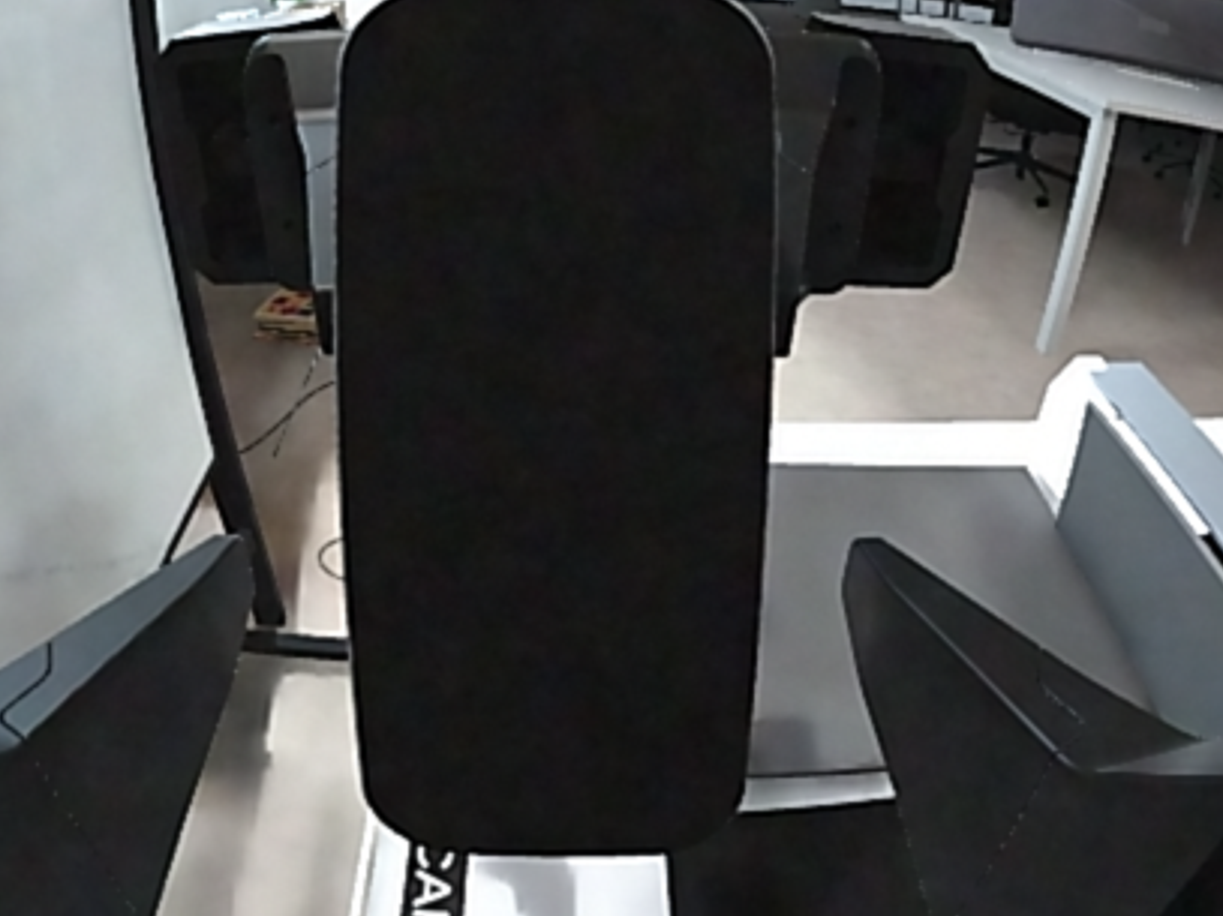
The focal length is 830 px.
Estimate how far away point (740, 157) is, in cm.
10.0
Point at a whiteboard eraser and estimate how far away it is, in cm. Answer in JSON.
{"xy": [557, 632], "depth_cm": 10.6}
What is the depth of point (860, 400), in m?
1.921
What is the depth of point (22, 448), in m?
0.552
